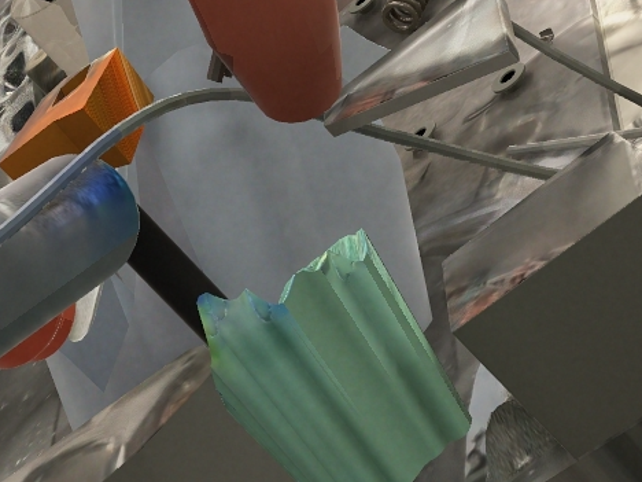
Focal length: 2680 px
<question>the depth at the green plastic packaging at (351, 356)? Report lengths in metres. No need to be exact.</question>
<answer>1.2 m</answer>
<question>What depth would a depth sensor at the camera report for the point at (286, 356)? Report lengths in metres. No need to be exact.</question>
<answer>1.2 m</answer>
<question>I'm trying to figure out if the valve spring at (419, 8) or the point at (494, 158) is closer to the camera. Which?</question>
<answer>the point at (494, 158)</answer>
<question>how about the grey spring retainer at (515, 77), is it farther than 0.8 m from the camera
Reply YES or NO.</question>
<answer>YES</answer>
